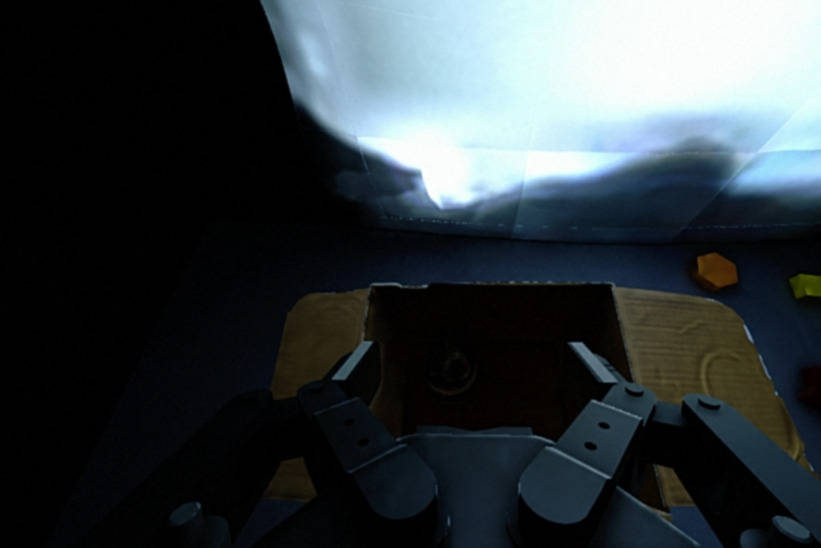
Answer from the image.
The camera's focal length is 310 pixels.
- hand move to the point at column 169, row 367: 14in to the left, 5in down, 8in forward.
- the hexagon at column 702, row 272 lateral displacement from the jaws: 12in to the right.
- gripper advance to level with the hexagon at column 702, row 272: 10in.
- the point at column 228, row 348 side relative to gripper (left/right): Left.
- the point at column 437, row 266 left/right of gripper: Left.
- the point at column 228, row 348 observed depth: 15in.
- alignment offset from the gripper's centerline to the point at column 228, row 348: 12in to the left, 4in down.
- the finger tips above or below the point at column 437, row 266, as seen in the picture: Below.
